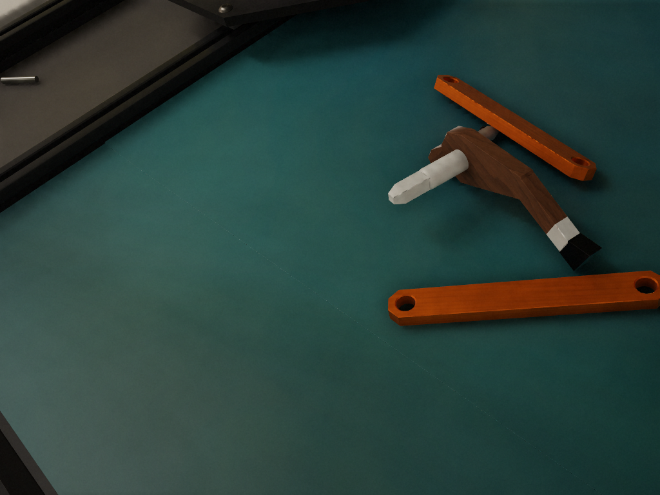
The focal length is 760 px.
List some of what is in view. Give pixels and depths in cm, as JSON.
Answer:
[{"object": "foreleg", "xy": [495, 175], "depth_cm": 31.5}, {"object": "link", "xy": [541, 299], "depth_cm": 28.9}]

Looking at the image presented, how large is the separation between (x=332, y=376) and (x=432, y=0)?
270 mm

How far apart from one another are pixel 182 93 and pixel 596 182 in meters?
0.241

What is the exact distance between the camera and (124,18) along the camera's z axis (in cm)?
54.9

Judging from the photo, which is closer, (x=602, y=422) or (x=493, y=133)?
(x=602, y=422)

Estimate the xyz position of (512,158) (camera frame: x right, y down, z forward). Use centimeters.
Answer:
(7.4, -3.6, 30.9)

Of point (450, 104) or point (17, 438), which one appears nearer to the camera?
point (17, 438)

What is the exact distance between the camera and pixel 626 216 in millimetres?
316

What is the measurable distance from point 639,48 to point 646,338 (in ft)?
0.597

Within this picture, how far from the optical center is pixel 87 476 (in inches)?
11.24

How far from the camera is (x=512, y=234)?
1.059 feet

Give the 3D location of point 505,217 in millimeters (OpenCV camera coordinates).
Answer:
(76, -13, 330)

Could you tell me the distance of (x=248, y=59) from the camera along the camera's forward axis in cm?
46.0

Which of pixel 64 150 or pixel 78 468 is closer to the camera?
pixel 78 468

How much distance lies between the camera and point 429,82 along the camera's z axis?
408 mm

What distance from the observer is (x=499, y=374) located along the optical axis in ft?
0.913

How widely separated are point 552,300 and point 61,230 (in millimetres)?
245

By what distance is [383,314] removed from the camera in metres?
0.308
